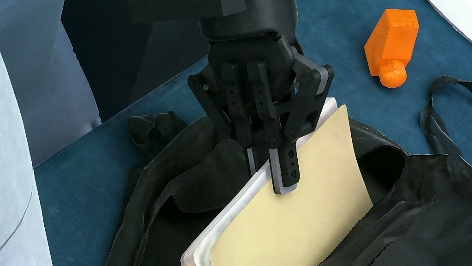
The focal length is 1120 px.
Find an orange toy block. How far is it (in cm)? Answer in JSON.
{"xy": [387, 41], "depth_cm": 109.7}
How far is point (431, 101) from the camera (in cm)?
112.9
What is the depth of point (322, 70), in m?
0.813
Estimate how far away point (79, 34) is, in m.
1.334
